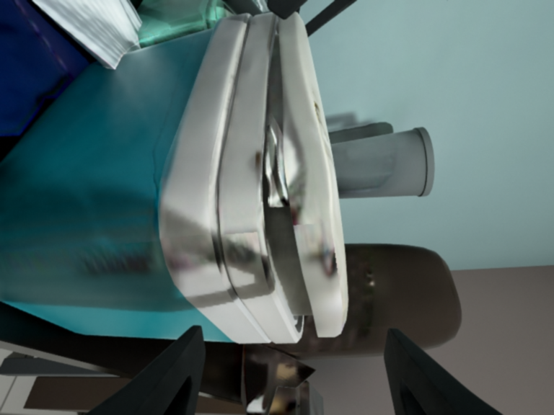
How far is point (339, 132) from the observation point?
29.57 inches

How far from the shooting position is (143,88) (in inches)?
8.17

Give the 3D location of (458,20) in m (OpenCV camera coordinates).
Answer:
(0.321, -0.332, 0.540)

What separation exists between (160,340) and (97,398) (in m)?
0.704

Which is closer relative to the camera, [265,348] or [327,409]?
[265,348]

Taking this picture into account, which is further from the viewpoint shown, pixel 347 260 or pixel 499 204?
pixel 499 204

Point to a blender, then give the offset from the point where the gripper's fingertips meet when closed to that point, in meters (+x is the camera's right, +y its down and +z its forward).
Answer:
[368,170], offset (0.180, -0.121, 0.513)

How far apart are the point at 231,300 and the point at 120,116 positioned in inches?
5.27

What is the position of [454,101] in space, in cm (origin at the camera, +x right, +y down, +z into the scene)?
(39.0, -23.5, 67.2)

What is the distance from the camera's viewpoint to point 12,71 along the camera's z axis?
0.202 metres

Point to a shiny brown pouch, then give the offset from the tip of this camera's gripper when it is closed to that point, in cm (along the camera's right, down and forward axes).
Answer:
(291,372), offset (2.4, 30.0, 53.1)

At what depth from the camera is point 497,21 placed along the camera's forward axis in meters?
0.539

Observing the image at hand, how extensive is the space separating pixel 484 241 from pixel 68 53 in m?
1.351

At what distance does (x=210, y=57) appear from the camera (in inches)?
7.89

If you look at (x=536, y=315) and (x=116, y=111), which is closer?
(x=116, y=111)

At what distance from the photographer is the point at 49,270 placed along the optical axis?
150 millimetres

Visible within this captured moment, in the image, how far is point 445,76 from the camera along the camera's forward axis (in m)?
0.626

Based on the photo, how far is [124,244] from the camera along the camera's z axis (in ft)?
0.456

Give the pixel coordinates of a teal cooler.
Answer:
(161,248)

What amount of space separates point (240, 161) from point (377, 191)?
0.553 m
